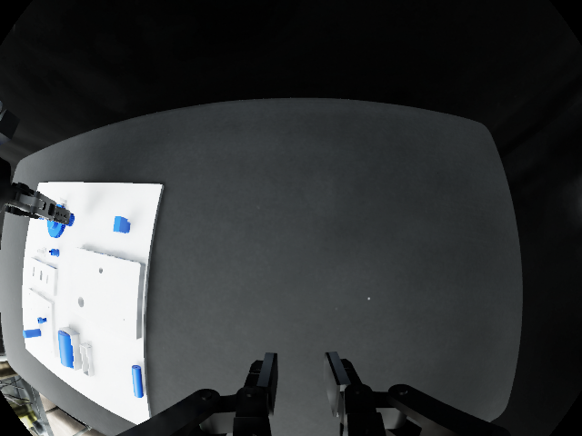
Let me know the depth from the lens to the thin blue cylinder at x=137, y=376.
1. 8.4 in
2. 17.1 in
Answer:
1
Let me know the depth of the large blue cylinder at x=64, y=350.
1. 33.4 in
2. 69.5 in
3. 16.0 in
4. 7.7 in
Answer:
4
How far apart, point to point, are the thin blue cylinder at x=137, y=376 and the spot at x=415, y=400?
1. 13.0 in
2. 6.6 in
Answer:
1
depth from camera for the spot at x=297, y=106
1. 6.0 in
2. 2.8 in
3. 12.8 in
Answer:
3
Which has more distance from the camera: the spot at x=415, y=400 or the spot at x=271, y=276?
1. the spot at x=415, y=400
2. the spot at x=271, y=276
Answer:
2
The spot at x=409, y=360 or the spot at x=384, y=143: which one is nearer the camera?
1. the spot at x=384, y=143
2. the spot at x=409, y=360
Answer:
2
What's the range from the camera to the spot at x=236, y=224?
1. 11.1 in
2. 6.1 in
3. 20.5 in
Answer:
1
